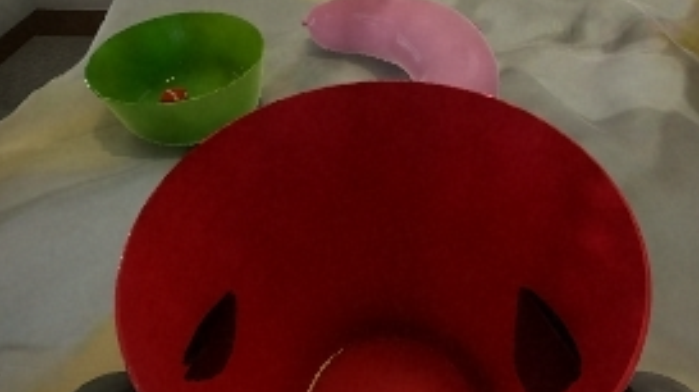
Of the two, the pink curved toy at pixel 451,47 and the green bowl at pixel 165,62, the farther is the green bowl.
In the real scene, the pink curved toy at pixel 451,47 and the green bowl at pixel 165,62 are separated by 23.3 cm, point to point.
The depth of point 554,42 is 40.4 cm.
